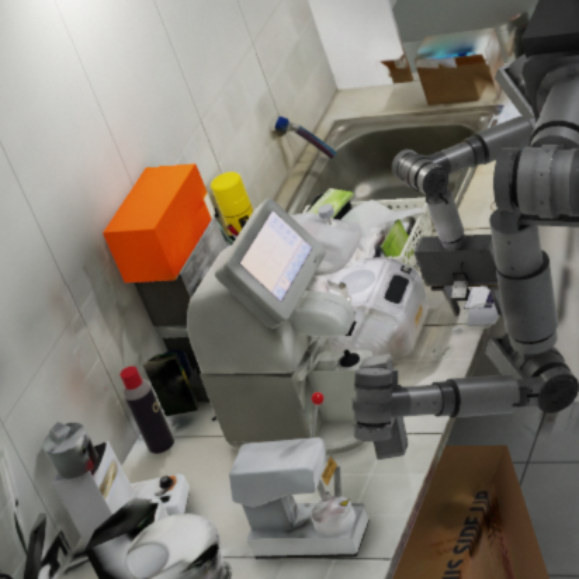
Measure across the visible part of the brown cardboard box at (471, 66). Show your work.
Real size: about 19.3 cm
Opposite edges: (418, 73), (504, 62)
Size in pixels = sqrt((504 - 418)^2 + (73 - 62)^2) = 87 px
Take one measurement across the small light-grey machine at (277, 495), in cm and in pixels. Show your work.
Real size: about 17.6 cm
Opposite edges: (243, 509), (339, 472)
Size in pixels = sqrt((339 - 243)^2 + (509 - 472)^2) = 103 px
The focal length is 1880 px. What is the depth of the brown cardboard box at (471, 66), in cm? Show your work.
Distance from the camera = focal length * real size / size in pixels = 1880 * 19.3 / 87 = 417.1 cm
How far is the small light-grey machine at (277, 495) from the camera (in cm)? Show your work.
Distance from the camera = focal length * real size / size in pixels = 1880 * 17.6 / 103 = 321.2 cm
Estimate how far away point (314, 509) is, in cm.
307.9
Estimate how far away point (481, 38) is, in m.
4.109
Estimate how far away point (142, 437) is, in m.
3.446
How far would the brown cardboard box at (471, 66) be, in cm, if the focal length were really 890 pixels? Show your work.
Distance from the camera = focal length * real size / size in pixels = 890 * 19.3 / 87 = 197.4 cm
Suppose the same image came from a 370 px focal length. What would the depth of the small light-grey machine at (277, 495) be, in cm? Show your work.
Distance from the camera = focal length * real size / size in pixels = 370 * 17.6 / 103 = 63.2 cm
